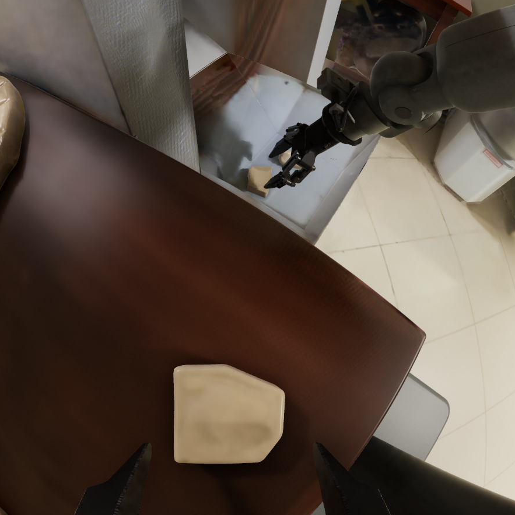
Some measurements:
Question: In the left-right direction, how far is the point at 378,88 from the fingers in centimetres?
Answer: right: 17.7 cm

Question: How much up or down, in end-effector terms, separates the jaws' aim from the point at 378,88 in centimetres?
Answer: up: 25.6 cm

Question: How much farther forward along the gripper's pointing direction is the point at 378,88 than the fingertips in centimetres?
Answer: 22.1 cm

